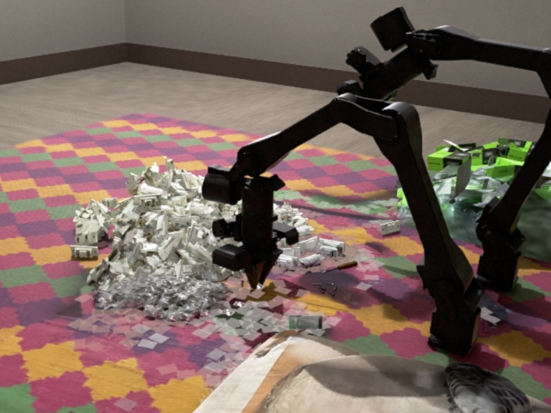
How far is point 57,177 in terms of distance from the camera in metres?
1.818

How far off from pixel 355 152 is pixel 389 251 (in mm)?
735

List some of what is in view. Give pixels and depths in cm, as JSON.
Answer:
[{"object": "grey striped cloth", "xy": [468, 391], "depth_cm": 90.5}, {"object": "green carton", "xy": [502, 170], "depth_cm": 148.7}]

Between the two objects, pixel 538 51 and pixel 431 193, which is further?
pixel 538 51

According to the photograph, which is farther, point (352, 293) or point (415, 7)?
point (415, 7)

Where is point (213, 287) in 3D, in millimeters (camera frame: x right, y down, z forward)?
(-114, 148, 1242)

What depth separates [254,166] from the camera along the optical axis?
1161mm

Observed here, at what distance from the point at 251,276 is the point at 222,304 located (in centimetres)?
8.5

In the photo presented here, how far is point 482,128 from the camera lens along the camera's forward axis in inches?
98.69

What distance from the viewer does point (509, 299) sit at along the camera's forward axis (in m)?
1.296

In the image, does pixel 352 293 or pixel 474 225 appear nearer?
pixel 352 293

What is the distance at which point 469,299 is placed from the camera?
1.094 meters

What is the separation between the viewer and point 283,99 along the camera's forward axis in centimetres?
283.3

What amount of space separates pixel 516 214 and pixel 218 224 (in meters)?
0.541

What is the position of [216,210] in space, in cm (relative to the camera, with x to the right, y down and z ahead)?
(-12.3, 0.9, 142.1)

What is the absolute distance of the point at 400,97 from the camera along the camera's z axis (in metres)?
2.851

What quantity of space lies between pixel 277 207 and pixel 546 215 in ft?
1.860

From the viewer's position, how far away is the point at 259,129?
2376 millimetres
